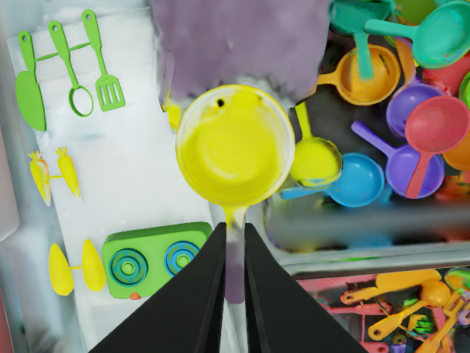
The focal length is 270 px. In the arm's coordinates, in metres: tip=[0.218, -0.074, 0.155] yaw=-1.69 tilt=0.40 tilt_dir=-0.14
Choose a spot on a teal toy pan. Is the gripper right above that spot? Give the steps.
Teal toy pan: at (447, 29)
Going straight down, the gripper lands at: (235, 187)
Offset right in the image: about 0.145 m
Offset up in the image: about 0.117 m
Image right, in the arm's axes = (cos(yaw), sin(yaw)) = (cos(-1.69), sin(-1.69)) = (-0.119, -0.993)
Image up, in the arm's axes = (-sin(yaw), cos(yaw)) = (0.993, -0.119)
Move = offset right * image right + offset up * image up = 0.145 * (-0.119, -0.993) + 0.117 * (0.993, -0.119) = (0.099, -0.158) m
New position = tip + move = (0.218, -0.074) + (0.099, -0.158) = (0.317, -0.232) m
Length of the move = sqrt(0.099^2 + (-0.158)^2) = 0.186 m
Lined up (within 0.02 m)? 0.186 >= 0.02, so no
